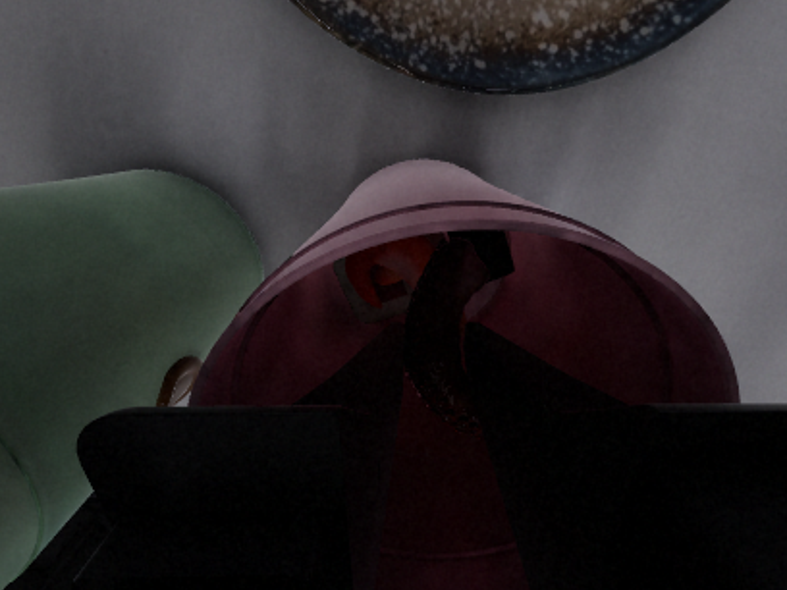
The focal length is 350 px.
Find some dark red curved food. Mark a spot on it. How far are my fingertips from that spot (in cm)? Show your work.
Where the fingertips would meet: pixel (428, 338), depth ~ 11.4 cm
Dark red curved food: pixel (429, 338), depth ~ 10.4 cm
Forward = object depth - fingertip depth = 10.4 - 11.4 = -1.0 cm
Right of the fingertips ~ 0.0 cm
Down from the fingertips ~ -0.1 cm
Straight-line distance = sqrt(forward**2 + right**2 + down**2) = sqrt((-1.0)**2 + 0.0**2 + (-0.1)**2) = 1.0 cm
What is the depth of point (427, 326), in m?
0.105
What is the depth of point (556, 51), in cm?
15.7
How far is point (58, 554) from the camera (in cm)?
24.7
